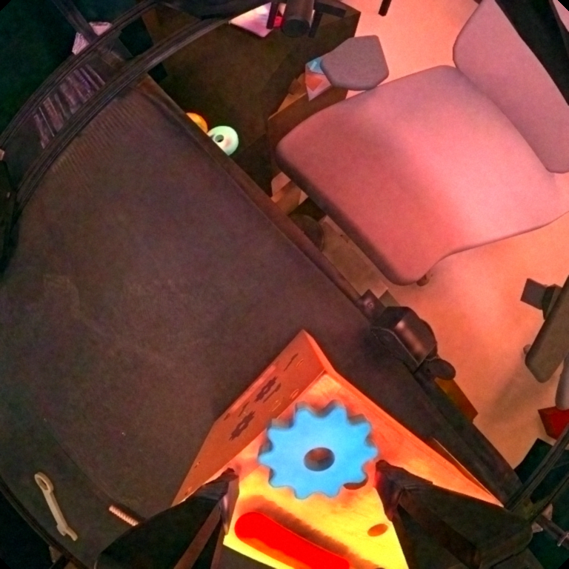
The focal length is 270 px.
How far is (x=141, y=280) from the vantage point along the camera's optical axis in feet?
0.784

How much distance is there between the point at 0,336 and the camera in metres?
0.235

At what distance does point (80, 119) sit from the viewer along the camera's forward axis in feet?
0.744

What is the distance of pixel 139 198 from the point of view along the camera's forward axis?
241mm

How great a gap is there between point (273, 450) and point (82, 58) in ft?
1.851

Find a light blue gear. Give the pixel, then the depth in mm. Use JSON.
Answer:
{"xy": [284, 441], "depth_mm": 101}

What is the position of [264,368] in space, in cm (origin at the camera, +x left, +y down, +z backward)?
(1.8, 7.6, -23.8)

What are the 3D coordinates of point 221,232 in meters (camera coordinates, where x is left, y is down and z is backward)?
(0.058, -0.048, -0.240)

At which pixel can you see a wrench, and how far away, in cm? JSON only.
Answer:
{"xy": [45, 477], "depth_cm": 22.6}

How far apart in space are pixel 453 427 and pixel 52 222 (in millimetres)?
532

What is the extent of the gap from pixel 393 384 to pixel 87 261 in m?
0.340

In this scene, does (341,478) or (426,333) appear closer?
(341,478)

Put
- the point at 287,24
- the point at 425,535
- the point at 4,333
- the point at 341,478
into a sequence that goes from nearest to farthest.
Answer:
the point at 425,535, the point at 341,478, the point at 287,24, the point at 4,333

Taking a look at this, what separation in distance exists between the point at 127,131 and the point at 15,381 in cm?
37.4

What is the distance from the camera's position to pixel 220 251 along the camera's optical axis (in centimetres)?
24.0

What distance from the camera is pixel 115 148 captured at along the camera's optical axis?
0.242m

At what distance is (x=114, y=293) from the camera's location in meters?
0.238

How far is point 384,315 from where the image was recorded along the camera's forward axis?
217 mm

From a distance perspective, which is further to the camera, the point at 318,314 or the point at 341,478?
the point at 318,314
